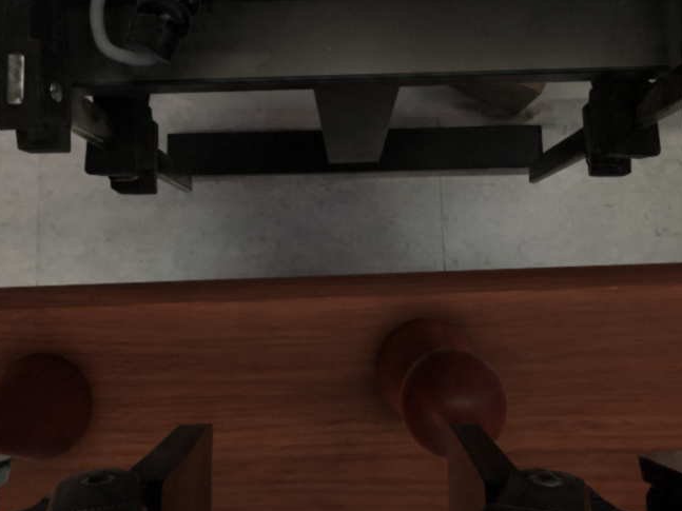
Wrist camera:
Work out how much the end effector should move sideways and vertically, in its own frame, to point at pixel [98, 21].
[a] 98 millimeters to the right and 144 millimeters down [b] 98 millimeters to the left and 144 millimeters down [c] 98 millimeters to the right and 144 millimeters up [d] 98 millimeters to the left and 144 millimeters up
[d]
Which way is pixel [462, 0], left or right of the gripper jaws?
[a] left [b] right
[b]
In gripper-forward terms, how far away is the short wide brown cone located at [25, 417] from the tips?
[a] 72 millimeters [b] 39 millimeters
[a]
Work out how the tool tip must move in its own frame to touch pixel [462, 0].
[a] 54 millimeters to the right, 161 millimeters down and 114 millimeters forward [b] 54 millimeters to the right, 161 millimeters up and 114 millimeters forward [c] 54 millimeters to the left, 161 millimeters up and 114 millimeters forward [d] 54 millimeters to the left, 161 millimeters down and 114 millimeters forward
[b]
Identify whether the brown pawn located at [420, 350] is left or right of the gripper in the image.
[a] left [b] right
[b]
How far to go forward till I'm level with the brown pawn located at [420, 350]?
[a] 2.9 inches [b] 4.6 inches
[a]
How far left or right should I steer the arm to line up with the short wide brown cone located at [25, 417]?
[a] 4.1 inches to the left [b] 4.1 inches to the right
[a]
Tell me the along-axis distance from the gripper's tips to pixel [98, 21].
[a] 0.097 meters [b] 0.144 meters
[a]
